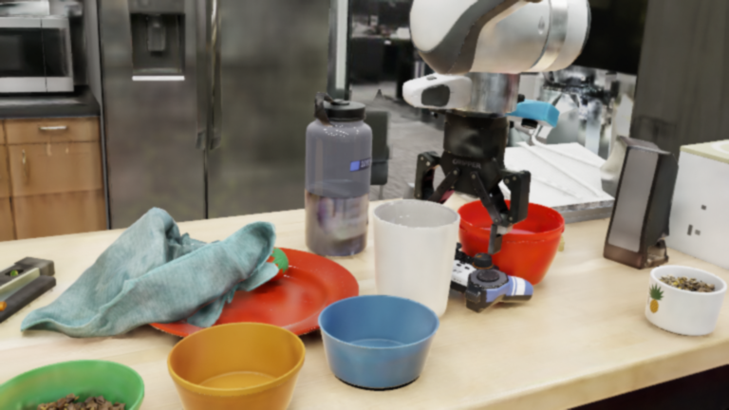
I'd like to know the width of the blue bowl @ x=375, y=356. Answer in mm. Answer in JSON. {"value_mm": 103}
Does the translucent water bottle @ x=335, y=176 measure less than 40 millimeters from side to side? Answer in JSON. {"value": false}
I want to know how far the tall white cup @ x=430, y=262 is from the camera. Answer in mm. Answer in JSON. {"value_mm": 780}
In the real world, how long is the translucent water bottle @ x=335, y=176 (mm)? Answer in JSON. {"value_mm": 182}
